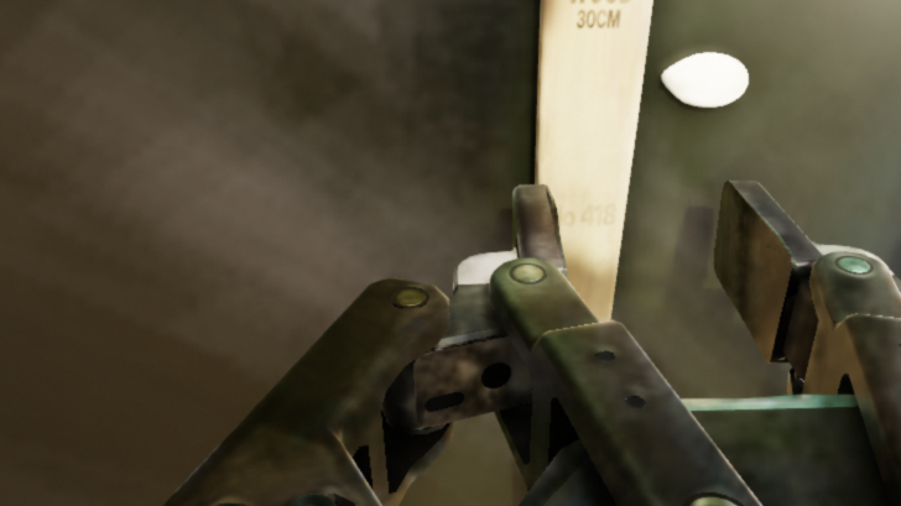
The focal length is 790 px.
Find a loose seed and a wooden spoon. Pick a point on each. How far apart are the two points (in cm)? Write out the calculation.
Loose seed: at (692, 85), depth ≈ 17.0 cm
Wooden spoon: at (582, 8), depth ≈ 15.5 cm
Gap in the image plane ≈ 2.8 cm
Depth gap = 17.0 − 15.5 = 1.5 cm
Total distance = √(gap in the image plane² + depth gap²) = √(2.8² + 1.5²) = 3.2 cm
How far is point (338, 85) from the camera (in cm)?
16.8
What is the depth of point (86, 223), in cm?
17.7
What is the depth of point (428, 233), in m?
0.186
